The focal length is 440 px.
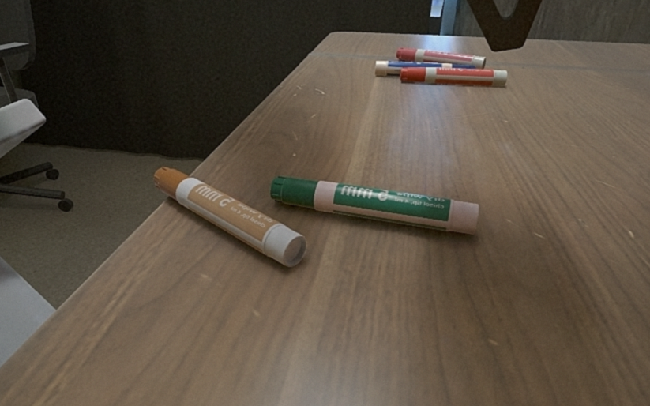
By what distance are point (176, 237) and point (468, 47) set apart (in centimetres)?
63.3

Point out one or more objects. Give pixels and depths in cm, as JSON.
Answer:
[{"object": "red marker", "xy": [451, 74], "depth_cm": 51.5}, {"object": "green marker", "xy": [343, 201], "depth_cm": 25.5}, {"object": "orange marker", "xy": [294, 246], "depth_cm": 22.1}]

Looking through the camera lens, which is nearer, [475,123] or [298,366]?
[298,366]

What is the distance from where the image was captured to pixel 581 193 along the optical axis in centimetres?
29.5

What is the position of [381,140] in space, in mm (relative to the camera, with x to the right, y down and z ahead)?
(47, -52, 369)

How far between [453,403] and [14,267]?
183.3 centimetres

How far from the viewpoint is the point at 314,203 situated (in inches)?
10.23

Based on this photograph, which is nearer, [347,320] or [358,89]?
[347,320]

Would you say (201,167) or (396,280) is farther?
(201,167)

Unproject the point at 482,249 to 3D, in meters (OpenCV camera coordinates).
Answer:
(0.084, 0.025, 0.237)

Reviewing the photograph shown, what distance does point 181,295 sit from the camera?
0.201m

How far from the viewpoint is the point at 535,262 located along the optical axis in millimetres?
229

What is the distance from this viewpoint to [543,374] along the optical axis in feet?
0.553

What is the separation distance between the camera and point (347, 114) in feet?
1.397

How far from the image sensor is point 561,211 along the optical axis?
0.899 feet

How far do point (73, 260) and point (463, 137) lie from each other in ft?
5.361

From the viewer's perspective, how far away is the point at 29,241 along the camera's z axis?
170.1cm

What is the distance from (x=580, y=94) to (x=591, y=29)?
5.474 ft
